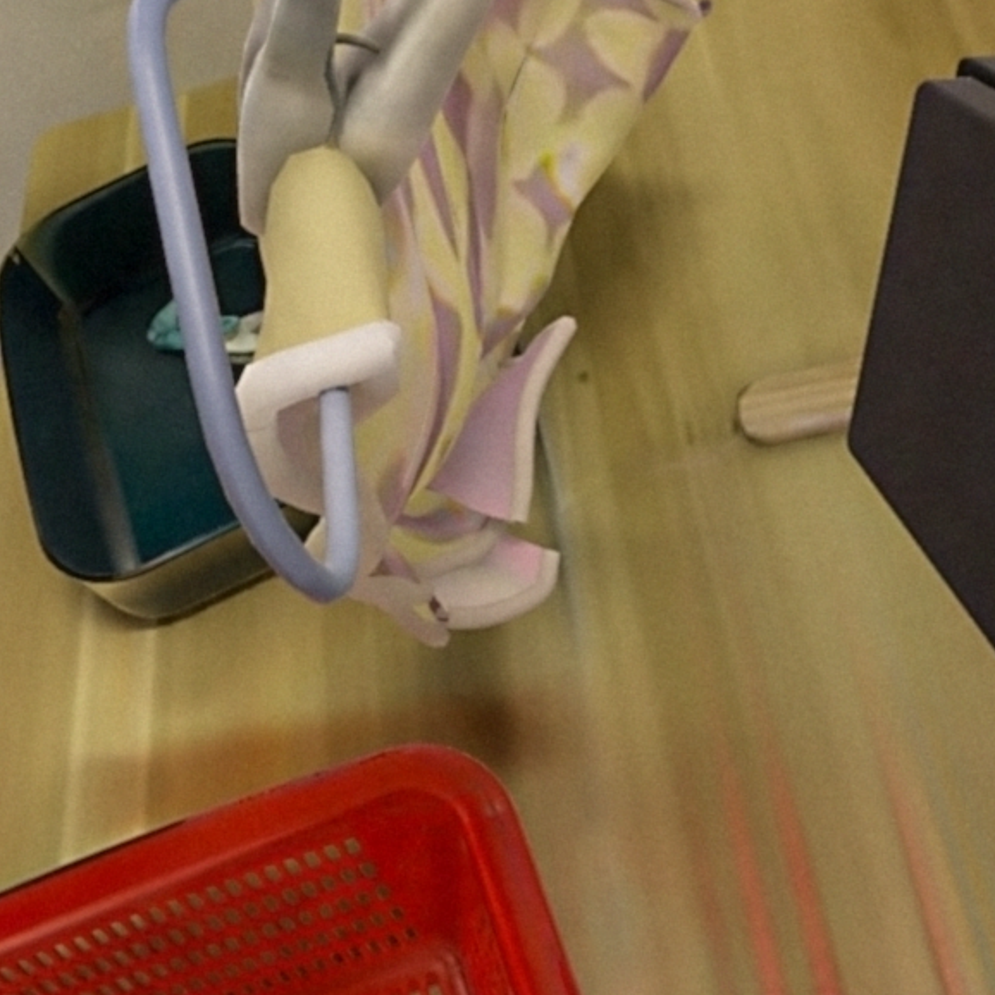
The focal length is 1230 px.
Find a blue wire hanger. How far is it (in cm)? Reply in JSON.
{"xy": [186, 229], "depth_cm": 10.8}
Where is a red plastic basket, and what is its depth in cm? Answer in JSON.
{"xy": [432, 839], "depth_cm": 41.1}
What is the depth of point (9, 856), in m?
0.541
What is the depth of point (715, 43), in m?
0.682
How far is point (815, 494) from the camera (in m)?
0.522
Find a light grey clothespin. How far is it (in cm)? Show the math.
Pixel: (400, 59)
Opposite edges: (258, 3), (463, 60)
Span in the image = sqrt((463 - 258)^2 + (60 - 3)^2) = 213 px
Physical span ≈ 2.6 cm
Distance = focal length * physical span / span in the image = 1230 * 2.6 / 213 = 15.0 cm
